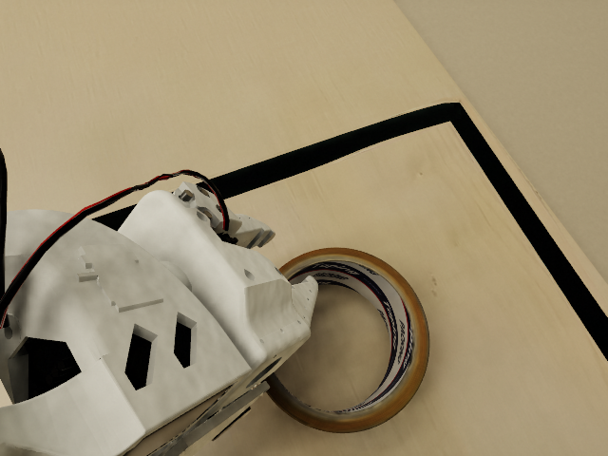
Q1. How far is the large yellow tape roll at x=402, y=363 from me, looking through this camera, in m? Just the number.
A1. 0.218

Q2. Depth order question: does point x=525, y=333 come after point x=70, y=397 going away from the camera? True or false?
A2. True.

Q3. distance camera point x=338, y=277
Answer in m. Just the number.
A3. 0.252

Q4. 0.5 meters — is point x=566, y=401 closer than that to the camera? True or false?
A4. True.

